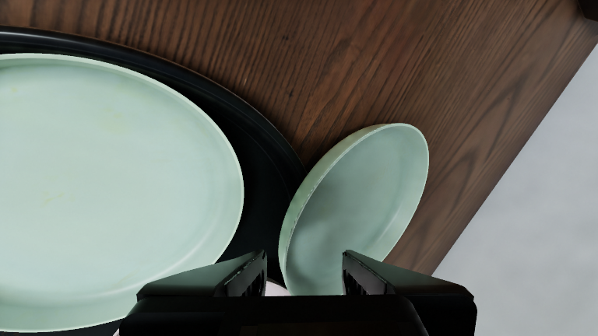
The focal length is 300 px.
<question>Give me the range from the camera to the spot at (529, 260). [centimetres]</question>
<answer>38.8</answer>
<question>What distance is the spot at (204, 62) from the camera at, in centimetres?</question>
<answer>18.2</answer>
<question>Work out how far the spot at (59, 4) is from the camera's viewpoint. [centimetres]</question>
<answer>14.2</answer>
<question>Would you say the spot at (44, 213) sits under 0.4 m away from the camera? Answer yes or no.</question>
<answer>yes</answer>
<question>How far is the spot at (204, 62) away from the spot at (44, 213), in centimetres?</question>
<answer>13.1</answer>
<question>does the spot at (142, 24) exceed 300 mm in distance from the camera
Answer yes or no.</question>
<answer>no</answer>
